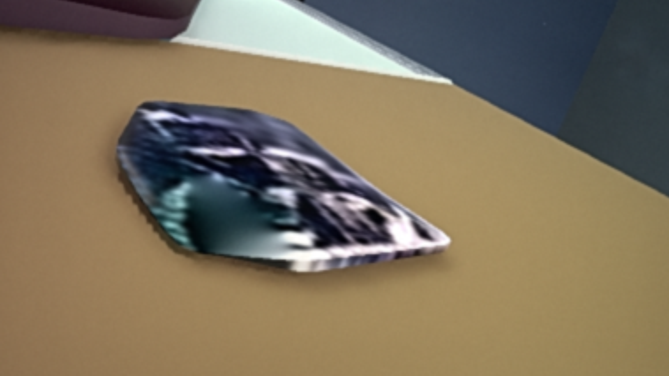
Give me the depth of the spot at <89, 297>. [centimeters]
15.0 cm

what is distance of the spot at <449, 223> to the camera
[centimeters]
25.8 cm

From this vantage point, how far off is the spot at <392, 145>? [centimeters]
33.0 cm

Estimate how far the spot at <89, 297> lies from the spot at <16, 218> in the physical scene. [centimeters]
3.6 cm

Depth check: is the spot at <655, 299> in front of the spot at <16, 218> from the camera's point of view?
no

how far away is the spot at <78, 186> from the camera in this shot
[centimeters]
19.5 cm

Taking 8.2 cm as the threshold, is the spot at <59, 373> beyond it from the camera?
yes

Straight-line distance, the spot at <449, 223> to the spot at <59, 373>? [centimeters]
16.3 cm

